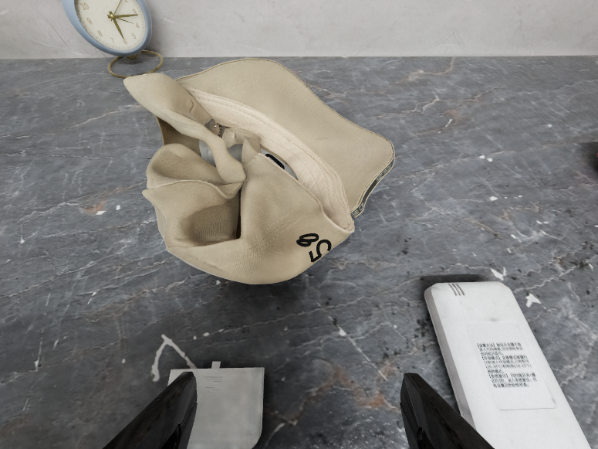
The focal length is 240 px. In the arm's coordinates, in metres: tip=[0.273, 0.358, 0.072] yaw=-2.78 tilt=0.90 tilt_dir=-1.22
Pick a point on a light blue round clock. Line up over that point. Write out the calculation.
Light blue round clock: at (113, 27)
Going straight down, the gripper lands at: (294, 382)
Gap right in the picture ≈ -0.213 m
Gap up in the picture ≈ 0.345 m
Picture right, in the arm's axes = (cos(yaw), sin(yaw)) = (cos(-2.78), sin(-2.78)) = (-0.935, -0.354)
Picture up, in the arm's axes = (-sin(yaw), cos(yaw)) = (0.354, -0.935)
Move = gap right × picture right + gap up × picture up = -0.213 × (-0.935, -0.354) + 0.345 × (0.354, -0.935) = (0.321, -0.247) m
Goal = tip + move = (0.273, 0.358) + (0.321, -0.247) = (0.594, 0.111) m
Distance to move = √(0.321² + (-0.247)²) = 0.405 m
Already lined up (within 0.02 m)? 0.405 ≥ 0.02, so no
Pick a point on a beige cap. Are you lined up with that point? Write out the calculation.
Beige cap: at (212, 147)
Going straight down, the gripper lands at: (294, 382)
Gap right in the picture ≈ -0.060 m
Gap up in the picture ≈ 0.143 m
Picture right, in the arm's axes = (cos(yaw), sin(yaw)) = (cos(-2.78), sin(-2.78)) = (-0.935, -0.354)
Picture up, in the arm's axes = (-sin(yaw), cos(yaw)) = (0.354, -0.935)
Move = gap right × picture right + gap up × picture up = -0.060 × (-0.935, -0.354) + 0.143 × (0.354, -0.935) = (0.107, -0.112) m
Goal = tip + move = (0.273, 0.358) + (0.107, -0.112) = (0.380, 0.246) m
Distance to move = √(0.107² + (-0.112)²) = 0.155 m
Lined up (within 0.02 m)? 0.155 ≥ 0.02, so no
